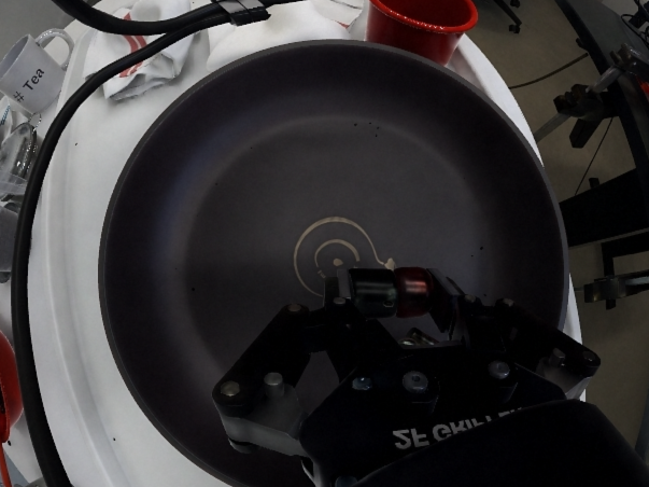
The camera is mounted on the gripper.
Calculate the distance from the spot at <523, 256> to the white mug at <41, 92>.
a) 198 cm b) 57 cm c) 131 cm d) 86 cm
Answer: b)
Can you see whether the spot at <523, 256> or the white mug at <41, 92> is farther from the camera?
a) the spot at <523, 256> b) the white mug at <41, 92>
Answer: b)
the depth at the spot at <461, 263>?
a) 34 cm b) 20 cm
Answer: b)
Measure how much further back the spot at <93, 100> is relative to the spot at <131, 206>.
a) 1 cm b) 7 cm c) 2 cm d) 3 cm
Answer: b)
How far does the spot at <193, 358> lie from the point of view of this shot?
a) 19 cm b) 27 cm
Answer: a)
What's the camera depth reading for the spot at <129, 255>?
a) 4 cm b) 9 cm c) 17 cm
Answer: c)
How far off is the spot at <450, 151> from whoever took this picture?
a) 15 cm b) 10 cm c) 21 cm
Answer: c)
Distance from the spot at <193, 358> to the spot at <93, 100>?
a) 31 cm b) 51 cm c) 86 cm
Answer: a)
